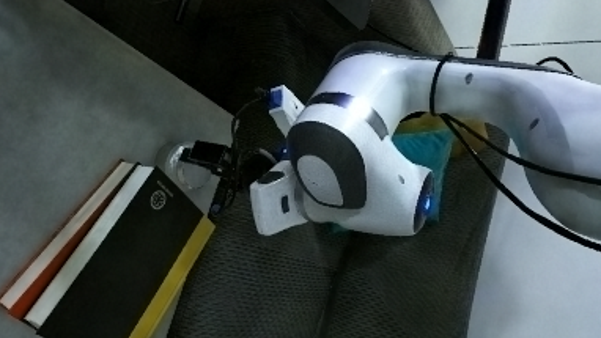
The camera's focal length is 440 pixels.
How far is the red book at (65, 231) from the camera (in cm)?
55.1
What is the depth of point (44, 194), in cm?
57.6
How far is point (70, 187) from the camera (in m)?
0.601
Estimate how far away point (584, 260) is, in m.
1.175
